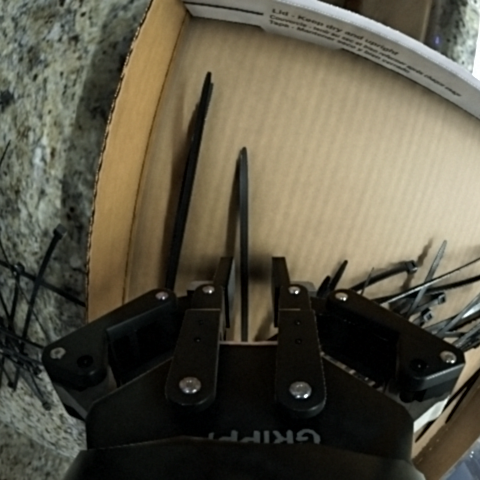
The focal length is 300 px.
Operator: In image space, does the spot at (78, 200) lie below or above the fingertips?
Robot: The spot at (78, 200) appears above the fingertips in the frame.
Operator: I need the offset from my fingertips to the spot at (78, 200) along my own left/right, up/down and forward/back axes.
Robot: Go 10.8 cm to the left, 4.2 cm up and 0.9 cm forward.
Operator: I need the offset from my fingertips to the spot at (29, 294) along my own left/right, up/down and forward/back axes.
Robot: Go 17.2 cm to the left, 2.6 cm down and 0.7 cm forward.
